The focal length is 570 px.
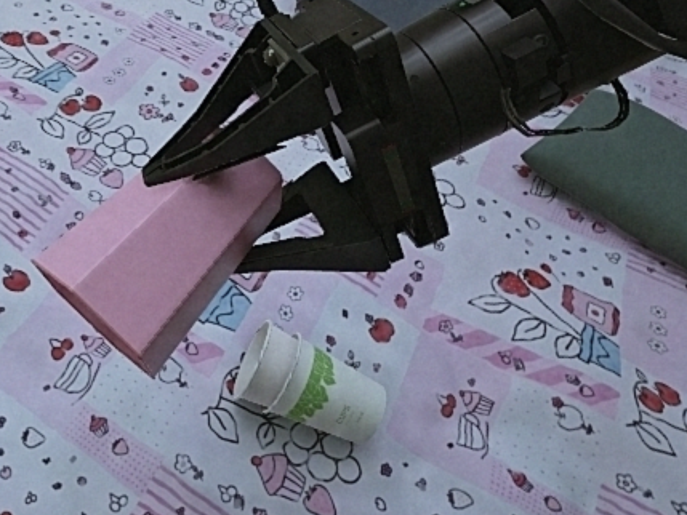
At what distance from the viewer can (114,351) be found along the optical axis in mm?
476

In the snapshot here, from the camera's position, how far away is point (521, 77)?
0.228 metres

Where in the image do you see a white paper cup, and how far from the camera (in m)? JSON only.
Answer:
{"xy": [271, 378], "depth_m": 0.460}

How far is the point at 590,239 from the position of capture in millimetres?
753

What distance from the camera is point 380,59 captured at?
199 millimetres

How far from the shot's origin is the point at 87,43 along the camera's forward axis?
25.80 inches

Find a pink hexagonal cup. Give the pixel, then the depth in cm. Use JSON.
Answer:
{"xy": [148, 280], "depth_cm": 20.1}

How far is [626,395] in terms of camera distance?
0.629m

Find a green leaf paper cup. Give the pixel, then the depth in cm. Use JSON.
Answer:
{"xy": [349, 413], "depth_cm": 48.1}

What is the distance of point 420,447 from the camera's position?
554 millimetres
